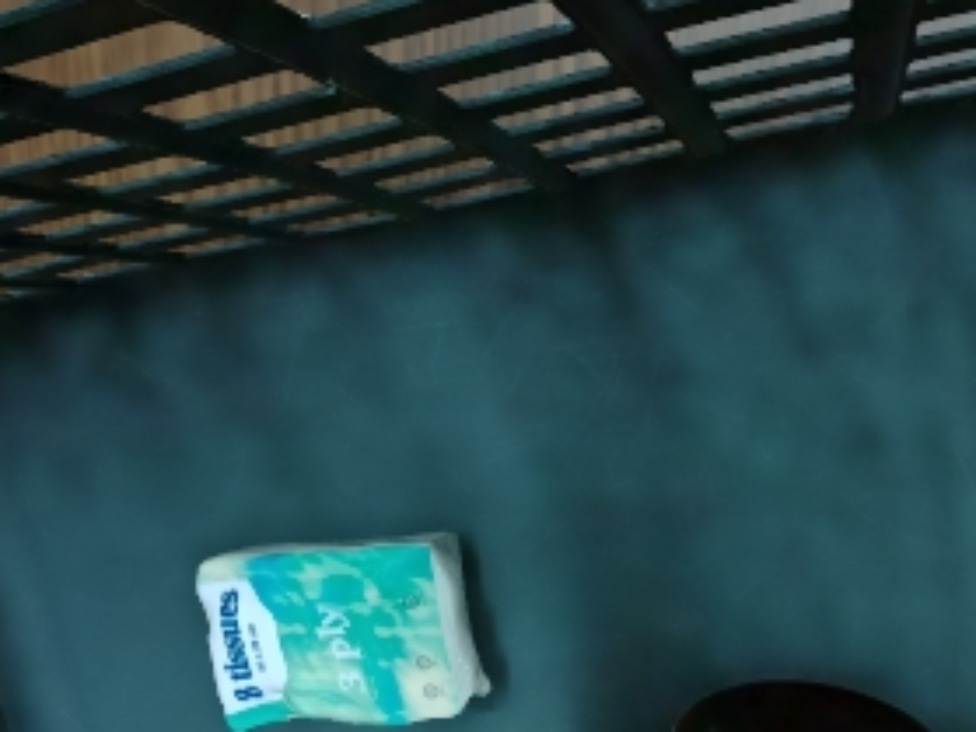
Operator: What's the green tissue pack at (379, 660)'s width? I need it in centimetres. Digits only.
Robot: 5.0
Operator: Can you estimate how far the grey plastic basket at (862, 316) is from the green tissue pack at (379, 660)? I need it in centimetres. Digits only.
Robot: 15.3
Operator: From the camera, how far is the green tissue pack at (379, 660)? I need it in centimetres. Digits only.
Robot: 25.8
